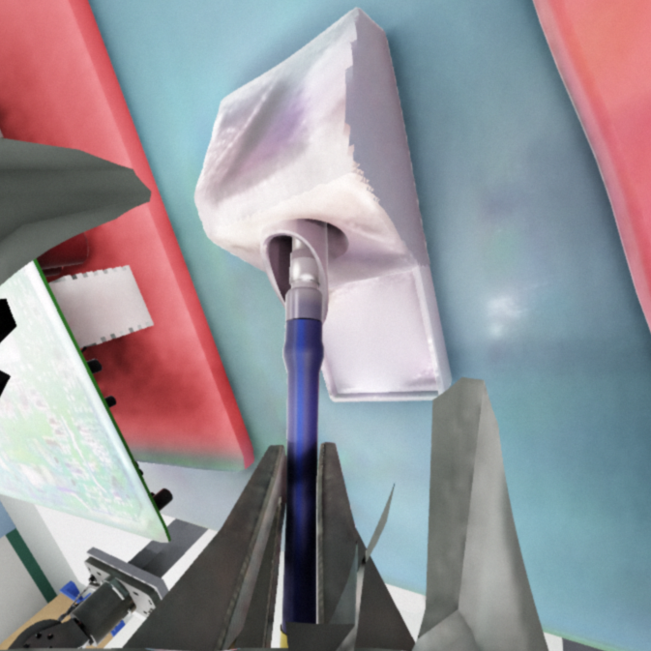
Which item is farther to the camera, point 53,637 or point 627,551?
point 53,637

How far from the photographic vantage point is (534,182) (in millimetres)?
133

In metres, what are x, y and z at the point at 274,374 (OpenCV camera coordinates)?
(-0.035, 0.035, 0.234)

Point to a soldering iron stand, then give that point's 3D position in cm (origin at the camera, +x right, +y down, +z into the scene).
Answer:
(339, 99), at (0.4, -6.5, 10.2)

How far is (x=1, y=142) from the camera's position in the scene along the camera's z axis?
0.043 feet

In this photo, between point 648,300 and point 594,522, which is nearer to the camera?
point 648,300

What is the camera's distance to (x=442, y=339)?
16.6 centimetres

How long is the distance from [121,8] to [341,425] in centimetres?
27.3

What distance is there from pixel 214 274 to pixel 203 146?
0.07 metres

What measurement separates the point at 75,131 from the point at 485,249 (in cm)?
26.0

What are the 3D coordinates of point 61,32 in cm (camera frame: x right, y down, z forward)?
(-15.2, -16.8, 21.0)

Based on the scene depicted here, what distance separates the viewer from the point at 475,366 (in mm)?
165

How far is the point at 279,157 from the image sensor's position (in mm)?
111

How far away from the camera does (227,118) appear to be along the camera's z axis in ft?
0.47

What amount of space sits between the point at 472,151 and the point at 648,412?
0.13 m

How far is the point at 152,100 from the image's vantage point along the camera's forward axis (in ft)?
0.70

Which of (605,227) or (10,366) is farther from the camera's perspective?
(10,366)

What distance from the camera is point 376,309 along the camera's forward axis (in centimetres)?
16.7
